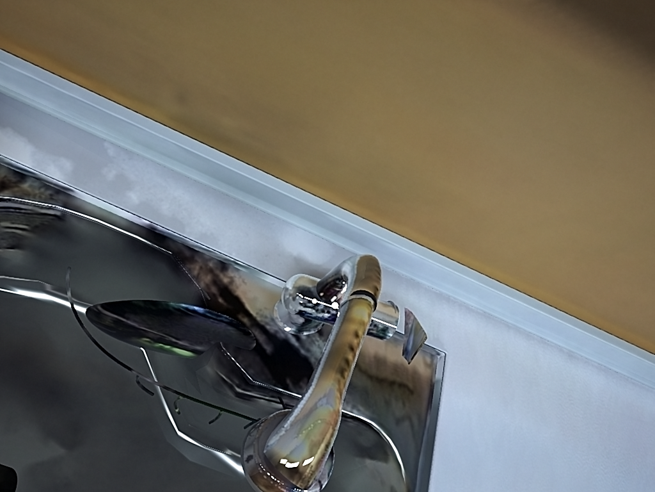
- please estimate depth for the faucet at pixel (352, 296)
(in m)
- 0.565 meters.
- Is it the case that the dark dish at pixel (194, 329) is closer to the camera than the spot at (568, 0)? Answer yes or no.
- No.
- Given the spot at (629, 235) and the spot at (497, 109), return the one closer to the camera.
- The spot at (497, 109).
- Need to know how much deeper the spot at (638, 400) is than the spot at (7, 90). (in m)
- 0.210 meters.
- What's the z-distance of the spot at (165, 339) from the camera in m?
- 0.772 meters.
- how far is the dark dish at pixel (194, 329) from the faucet at pixel (352, 296) in real life
(in m)
- 0.240 meters.
- From the camera, how far is the spot at (490, 140) in m?
- 0.692 meters.
